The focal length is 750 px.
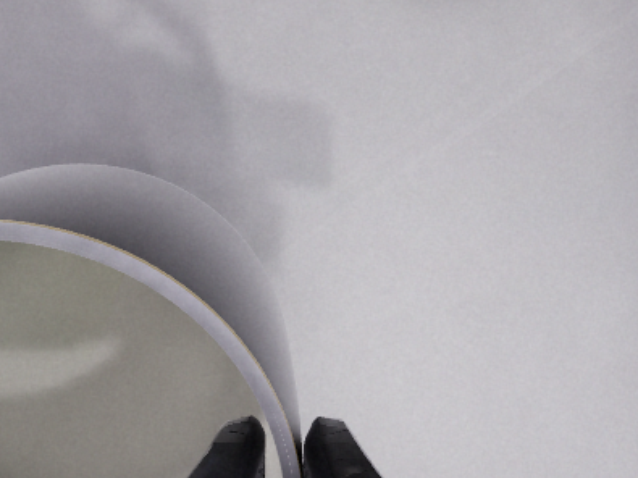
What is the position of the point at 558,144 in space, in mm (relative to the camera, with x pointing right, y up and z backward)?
(72, 29, -229)

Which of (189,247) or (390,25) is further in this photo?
(390,25)

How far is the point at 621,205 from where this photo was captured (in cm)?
23.4

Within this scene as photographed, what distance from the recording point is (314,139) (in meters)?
0.22

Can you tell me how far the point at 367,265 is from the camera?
22.6 centimetres

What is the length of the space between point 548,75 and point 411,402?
0.11 meters

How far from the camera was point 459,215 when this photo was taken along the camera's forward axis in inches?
8.97

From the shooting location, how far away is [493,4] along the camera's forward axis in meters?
0.22

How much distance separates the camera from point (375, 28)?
219 mm

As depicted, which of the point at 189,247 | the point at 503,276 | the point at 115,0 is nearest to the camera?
the point at 189,247

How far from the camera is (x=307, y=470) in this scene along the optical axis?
10.4 cm

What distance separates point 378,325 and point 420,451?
0.04m

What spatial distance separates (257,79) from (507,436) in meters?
0.14

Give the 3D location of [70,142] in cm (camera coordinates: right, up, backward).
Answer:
(-7.0, 2.7, -21.2)

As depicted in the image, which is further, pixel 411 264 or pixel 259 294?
pixel 411 264

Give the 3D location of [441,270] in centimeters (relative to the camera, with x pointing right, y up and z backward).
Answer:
(3.7, -1.0, -22.9)

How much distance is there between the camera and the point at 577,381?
0.783 ft

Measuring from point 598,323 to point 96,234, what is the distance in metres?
0.18

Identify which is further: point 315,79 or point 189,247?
point 315,79

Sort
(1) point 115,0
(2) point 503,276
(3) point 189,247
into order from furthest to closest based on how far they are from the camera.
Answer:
1. (2) point 503,276
2. (1) point 115,0
3. (3) point 189,247

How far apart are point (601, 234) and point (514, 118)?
4.6 cm

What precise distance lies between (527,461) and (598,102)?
0.11m

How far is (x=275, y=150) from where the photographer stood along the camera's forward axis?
0.22 meters
